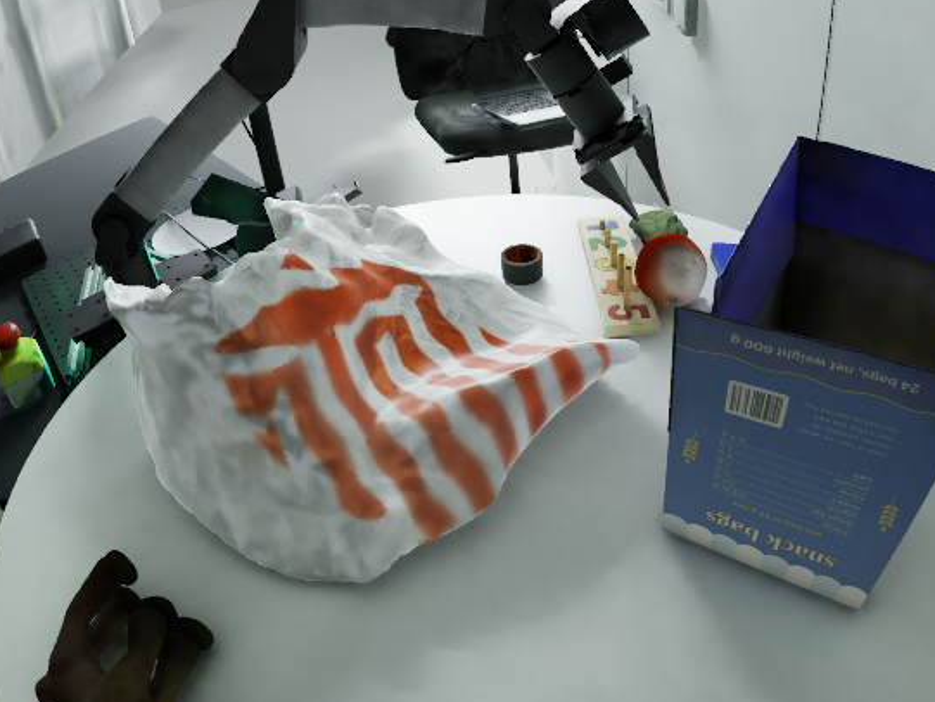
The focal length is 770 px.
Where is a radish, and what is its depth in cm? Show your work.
Position in the image: (662, 263)
Endpoints: (636, 261), (703, 254)
Size in the image = sqrt((703 - 636)**2 + (261 - 254)**2) = 67 px
Actual size ~ 6.9 cm
Distance = focal length * actual size / size in the image = 770 * 6.9 / 67 = 79.3 cm
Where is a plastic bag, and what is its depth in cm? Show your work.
Position in the image: (343, 400)
Endpoints: (242, 256), (490, 504)
Size in the image = sqrt((490 - 242)**2 + (504 - 256)**2) = 351 px
Actual size ~ 26.6 cm
Distance = focal length * actual size / size in the image = 770 * 26.6 / 351 = 58.4 cm
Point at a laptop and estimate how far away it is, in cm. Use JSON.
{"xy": [529, 113], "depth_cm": 190.7}
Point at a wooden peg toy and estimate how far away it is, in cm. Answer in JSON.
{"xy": [624, 313], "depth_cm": 75.7}
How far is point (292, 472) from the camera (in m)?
0.54
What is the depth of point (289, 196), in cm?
108.0
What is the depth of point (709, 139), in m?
1.64
